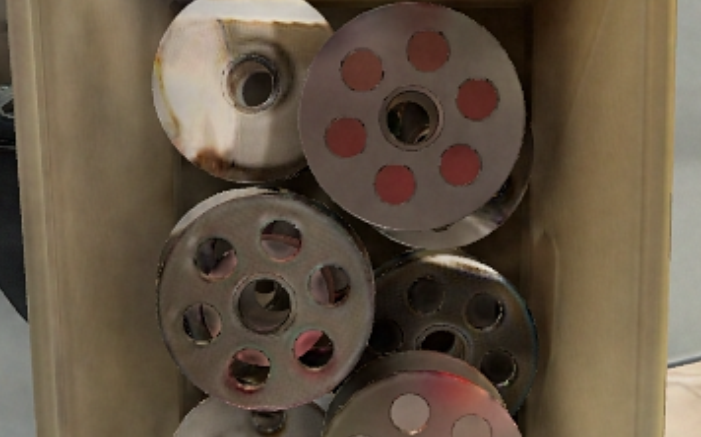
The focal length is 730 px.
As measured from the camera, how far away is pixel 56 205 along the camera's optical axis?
7.2 centimetres

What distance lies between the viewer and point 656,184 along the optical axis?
0.068 meters

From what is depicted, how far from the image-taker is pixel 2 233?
0.560 feet

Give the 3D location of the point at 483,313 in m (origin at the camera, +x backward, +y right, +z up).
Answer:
(-0.098, 0.018, -0.013)

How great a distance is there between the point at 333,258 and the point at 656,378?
0.123ft

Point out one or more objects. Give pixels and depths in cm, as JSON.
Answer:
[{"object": "white bobbin", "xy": [213, 136], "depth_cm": 9.7}, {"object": "red thread bobbin", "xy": [410, 197], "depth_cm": 8.5}, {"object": "grey metal bobbin", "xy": [221, 286], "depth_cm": 8.7}]

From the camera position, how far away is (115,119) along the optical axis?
0.087 metres

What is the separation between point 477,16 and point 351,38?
2.9 centimetres

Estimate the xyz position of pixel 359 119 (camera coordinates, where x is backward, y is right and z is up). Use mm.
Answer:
(-85, 1, 11)

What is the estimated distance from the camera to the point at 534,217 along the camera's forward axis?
0.104 metres

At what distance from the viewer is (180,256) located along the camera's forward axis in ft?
0.285

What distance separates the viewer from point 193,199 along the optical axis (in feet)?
0.356

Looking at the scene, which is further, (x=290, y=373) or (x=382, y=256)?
(x=382, y=256)

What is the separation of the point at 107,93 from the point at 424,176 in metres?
0.038

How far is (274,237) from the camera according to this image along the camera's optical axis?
0.296ft

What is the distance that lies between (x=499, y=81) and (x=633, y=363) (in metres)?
0.035

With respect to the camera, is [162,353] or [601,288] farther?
[162,353]
